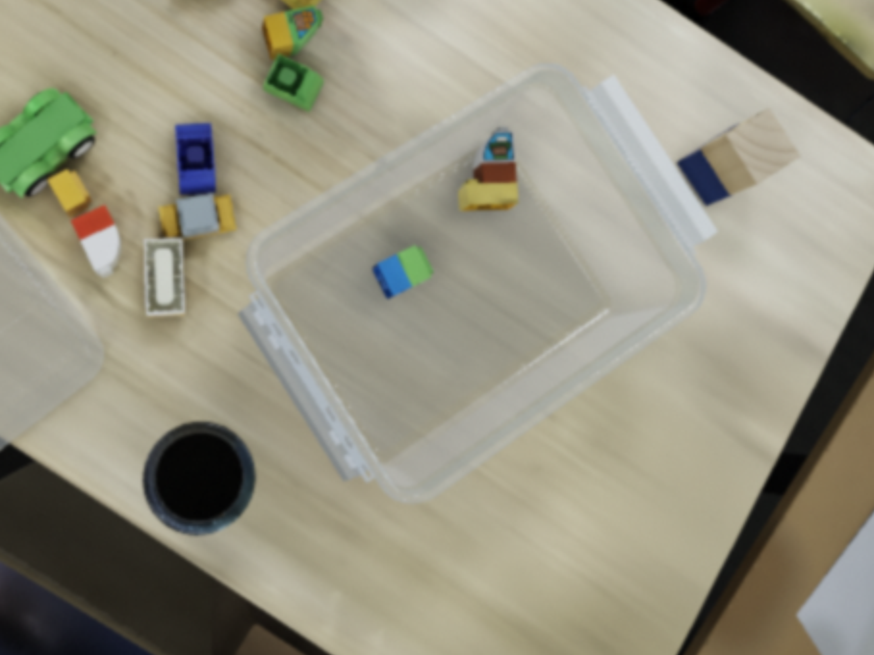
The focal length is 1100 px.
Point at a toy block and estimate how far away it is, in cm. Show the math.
Pixel: (499, 185)
Edges: (488, 138), (488, 209)
Span in the image = 209 - 138 = 71 px
Real span ≈ 6.8 cm
Depth = focal length * real span / span in the image = 1100 * 6.8 / 71 = 105.4 cm
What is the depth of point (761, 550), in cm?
112.9
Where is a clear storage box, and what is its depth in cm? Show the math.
Pixel: (443, 397)
Edges: (292, 400), (665, 152)
Span in the image = sqrt((665 - 292)^2 + (400 - 152)^2) = 448 px
Real span ≈ 37.1 cm
Depth = focal length * real span / span in the image = 1100 * 37.1 / 448 = 91.1 cm
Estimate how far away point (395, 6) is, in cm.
104.7
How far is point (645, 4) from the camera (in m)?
1.089
